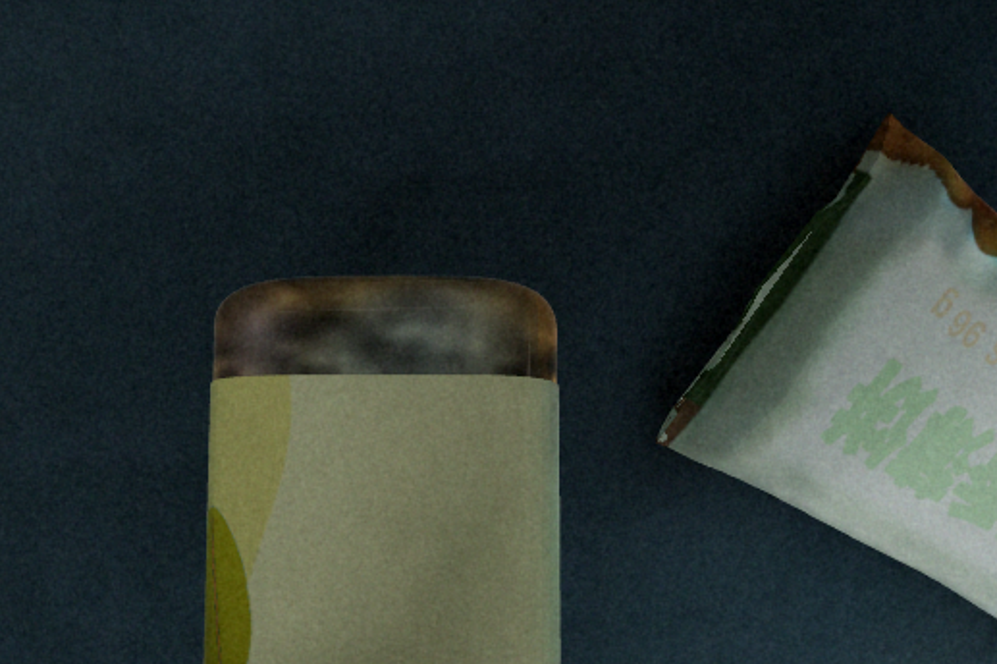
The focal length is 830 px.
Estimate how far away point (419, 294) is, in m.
0.127
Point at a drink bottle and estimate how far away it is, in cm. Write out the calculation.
Position in the image: (367, 500)
Opposite edges: (204, 597), (558, 597)
Size in the image = 558 − 204 = 354 px
True size ≈ 5.5 cm
Distance from the camera = focal length × true size / size in the image = 830 × 5.5 / 354 = 12.9 cm
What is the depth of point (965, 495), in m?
0.232
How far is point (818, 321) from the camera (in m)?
0.200
